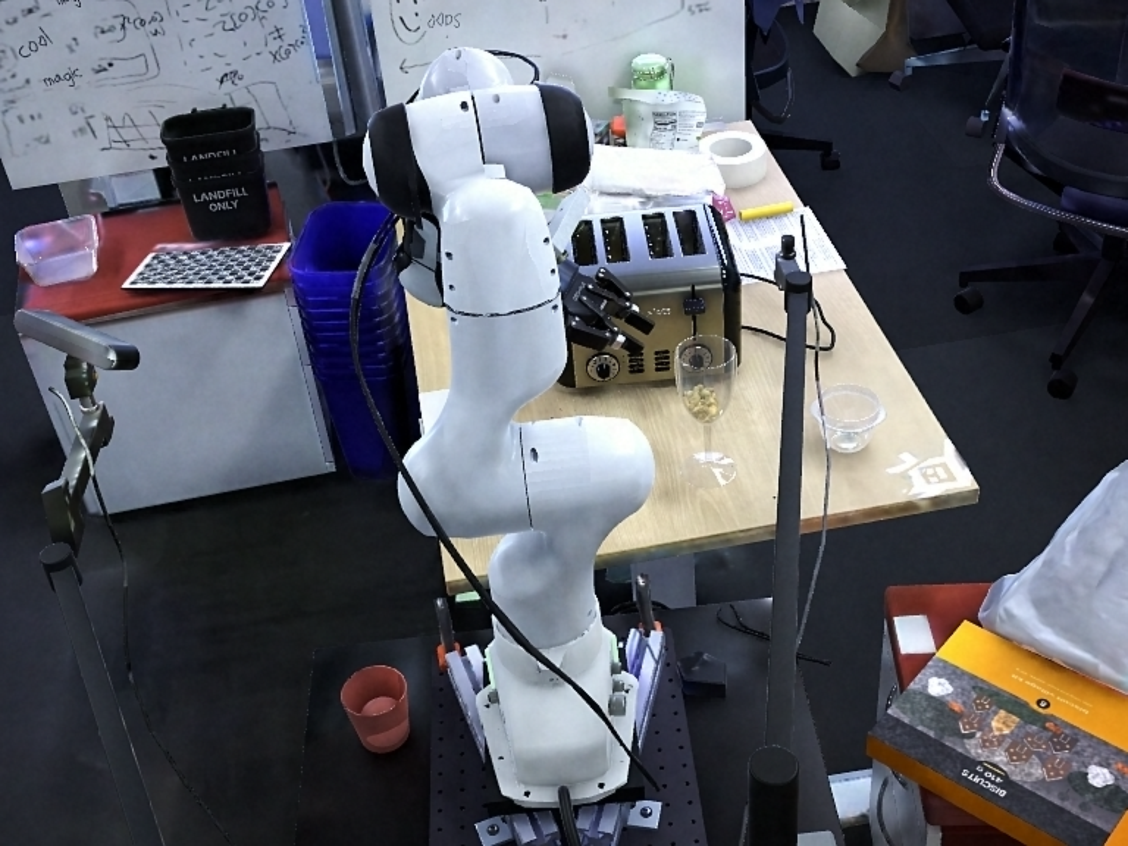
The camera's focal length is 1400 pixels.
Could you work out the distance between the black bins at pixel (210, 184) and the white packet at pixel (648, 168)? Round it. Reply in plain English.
Somewhere around 3ft.
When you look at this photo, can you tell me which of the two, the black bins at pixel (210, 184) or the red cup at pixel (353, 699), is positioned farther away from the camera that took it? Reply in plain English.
Looks like the black bins.
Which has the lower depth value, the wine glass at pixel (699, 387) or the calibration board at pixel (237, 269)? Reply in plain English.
The wine glass is closest.
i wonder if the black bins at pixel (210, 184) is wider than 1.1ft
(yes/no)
No
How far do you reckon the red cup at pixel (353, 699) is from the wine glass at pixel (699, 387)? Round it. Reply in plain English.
2ft or so.
